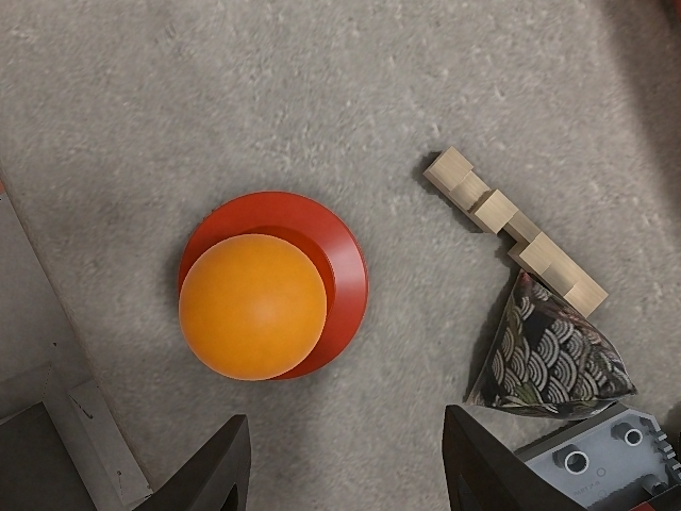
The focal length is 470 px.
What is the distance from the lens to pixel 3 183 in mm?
184

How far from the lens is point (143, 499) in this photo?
0.444 m

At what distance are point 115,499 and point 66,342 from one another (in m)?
0.158

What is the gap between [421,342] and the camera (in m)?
0.181

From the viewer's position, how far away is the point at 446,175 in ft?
0.535

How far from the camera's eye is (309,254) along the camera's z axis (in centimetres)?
16.2

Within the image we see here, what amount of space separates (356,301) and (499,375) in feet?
0.187

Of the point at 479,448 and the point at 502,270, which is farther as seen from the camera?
the point at 502,270

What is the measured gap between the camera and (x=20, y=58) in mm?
172

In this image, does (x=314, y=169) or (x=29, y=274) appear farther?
(x=29, y=274)

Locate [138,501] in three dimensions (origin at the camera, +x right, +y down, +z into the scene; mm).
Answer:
(-192, 234, 444)

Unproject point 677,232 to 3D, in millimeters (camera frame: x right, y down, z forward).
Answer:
(128, -9, 178)

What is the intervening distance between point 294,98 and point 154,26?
0.057 meters

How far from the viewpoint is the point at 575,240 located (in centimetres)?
17.8

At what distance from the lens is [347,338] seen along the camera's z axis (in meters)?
0.172

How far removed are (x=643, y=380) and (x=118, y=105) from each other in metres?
0.227

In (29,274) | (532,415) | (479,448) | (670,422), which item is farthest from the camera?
(29,274)
